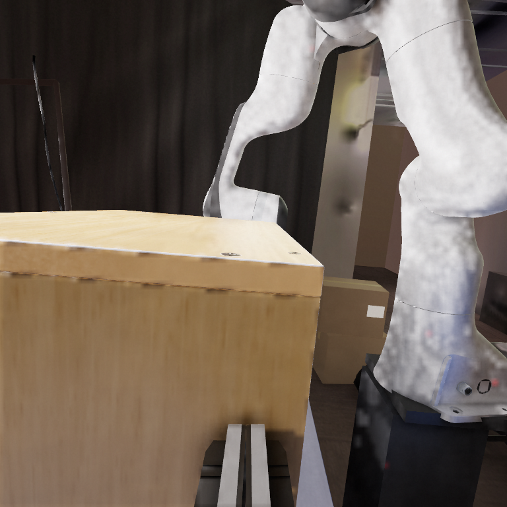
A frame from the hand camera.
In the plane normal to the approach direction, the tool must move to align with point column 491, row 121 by 28.6 centimetres to the right and 18.4 centimetres up.
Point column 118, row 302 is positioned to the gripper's left.
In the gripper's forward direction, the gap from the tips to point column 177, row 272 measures 1.0 centimetres.
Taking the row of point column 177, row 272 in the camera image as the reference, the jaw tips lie below it.
